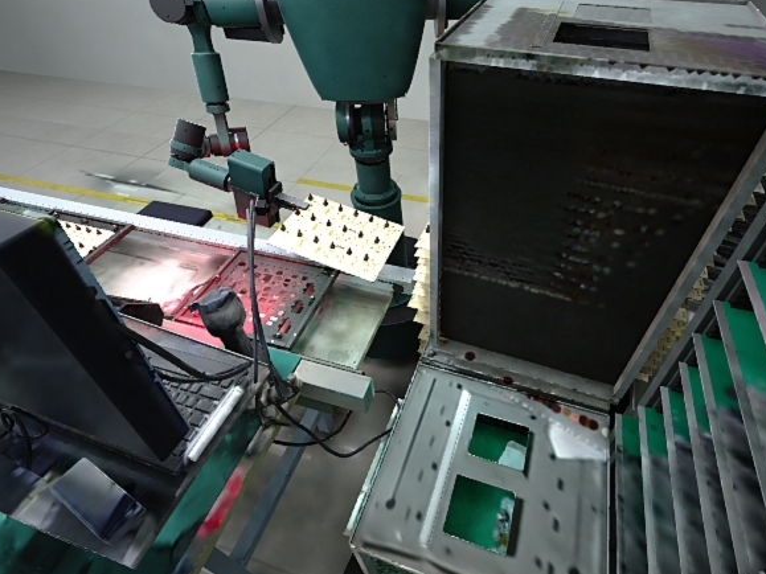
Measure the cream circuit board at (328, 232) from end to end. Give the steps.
Physical span ≈ 21.2 cm
Edges: (288, 217), (388, 254)
Apparent span = √((388 − 288)² + (254 − 217)²) = 107 px
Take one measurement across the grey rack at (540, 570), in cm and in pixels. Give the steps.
Physical span ≈ 35.8 cm
Edges: (370, 484), (608, 549)
Apparent span = √((608 − 370)² + (549 − 484)²) = 247 px
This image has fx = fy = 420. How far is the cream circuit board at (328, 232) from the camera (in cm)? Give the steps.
Depth = focal length × physical span ÷ apparent span = 420 × 21.2 ÷ 107 = 83.2 cm
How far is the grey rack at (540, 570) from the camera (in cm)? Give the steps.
Depth = focal length × physical span ÷ apparent span = 420 × 35.8 ÷ 247 = 60.9 cm
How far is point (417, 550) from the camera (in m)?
0.596
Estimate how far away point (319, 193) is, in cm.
252.5
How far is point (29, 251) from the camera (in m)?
0.274
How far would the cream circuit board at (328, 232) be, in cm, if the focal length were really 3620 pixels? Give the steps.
Depth = focal length × physical span ÷ apparent span = 3620 × 21.2 ÷ 107 = 717.2 cm
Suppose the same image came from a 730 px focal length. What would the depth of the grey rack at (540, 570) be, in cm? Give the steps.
Depth = focal length × physical span ÷ apparent span = 730 × 35.8 ÷ 247 = 105.8 cm
